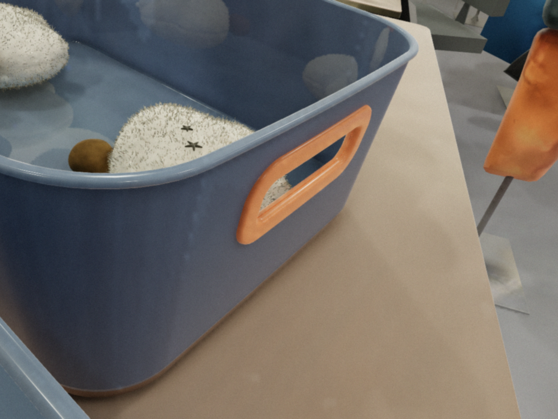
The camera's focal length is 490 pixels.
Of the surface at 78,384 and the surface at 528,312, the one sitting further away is the surface at 528,312.
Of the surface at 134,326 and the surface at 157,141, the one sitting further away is the surface at 157,141.
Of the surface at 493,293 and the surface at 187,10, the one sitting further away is the surface at 493,293.
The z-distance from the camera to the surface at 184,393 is 16.9 cm.
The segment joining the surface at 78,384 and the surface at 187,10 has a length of 23.1 cm.
